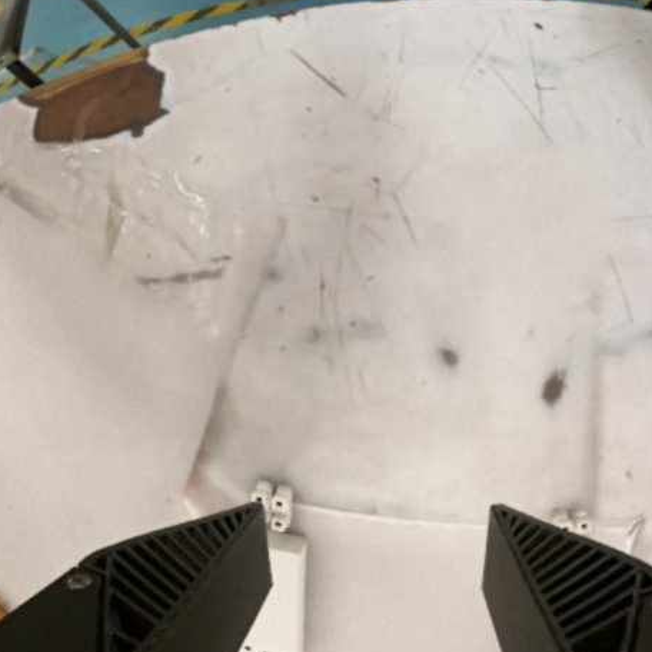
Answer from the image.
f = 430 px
Comparing pixel (45,415) with pixel (302,63), the nearer to the camera is pixel (302,63).
The depth of pixel (233,385) is 214 mm.
The 3D distance between pixel (45,415) and pixel (233,413) comes to 143 mm.
The photo places pixel (445,516) at a depth of 198 mm.
